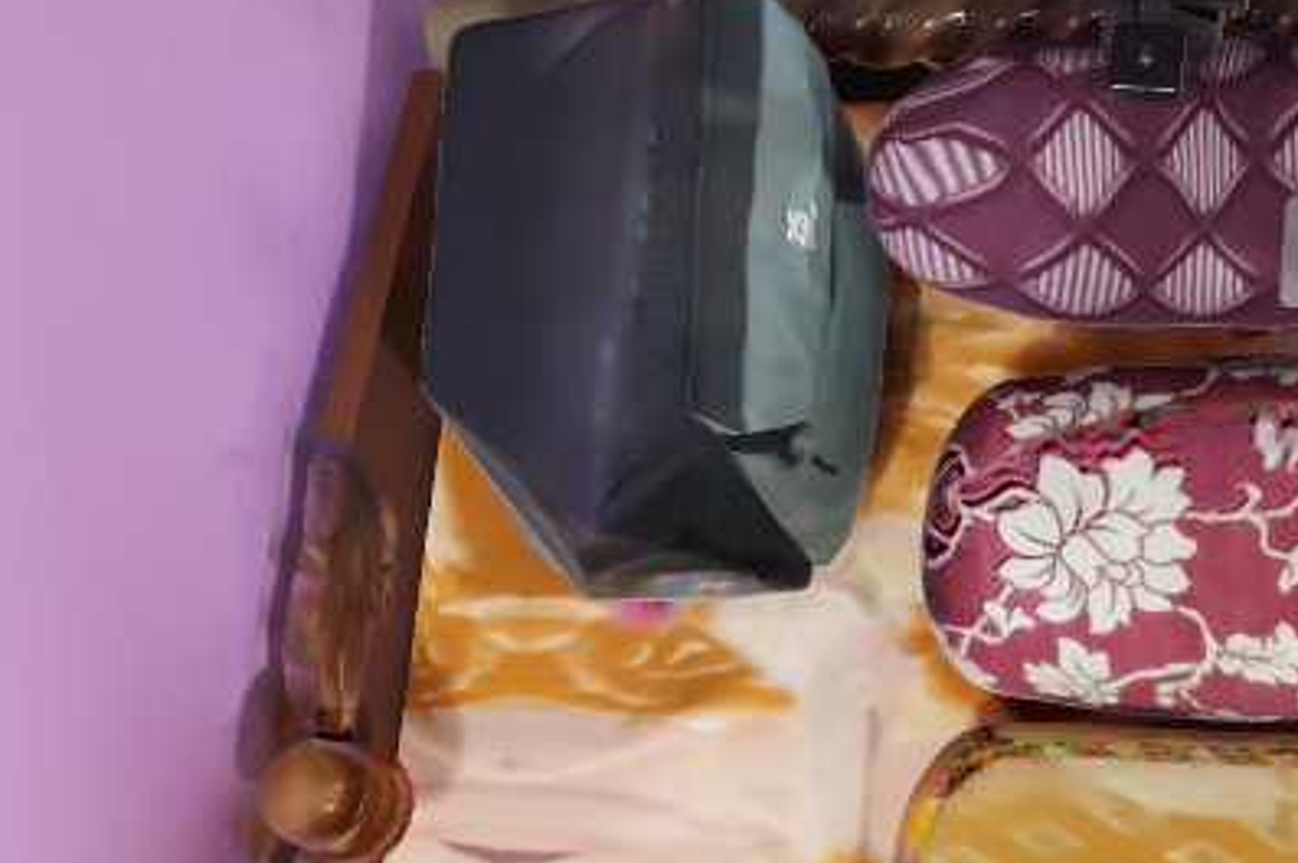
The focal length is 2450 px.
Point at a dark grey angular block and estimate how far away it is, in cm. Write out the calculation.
Location: (734, 426)
Opposite edges: (429, 290), (888, 290)
Size in the image = 888 - 429 = 459 px
Physical size ~ 32.1 cm
Distance = focal length * physical size / size in the image = 2450 * 32.1 / 459 = 171.3 cm
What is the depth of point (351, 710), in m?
1.73
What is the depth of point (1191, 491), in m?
1.56
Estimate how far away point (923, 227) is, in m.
1.55
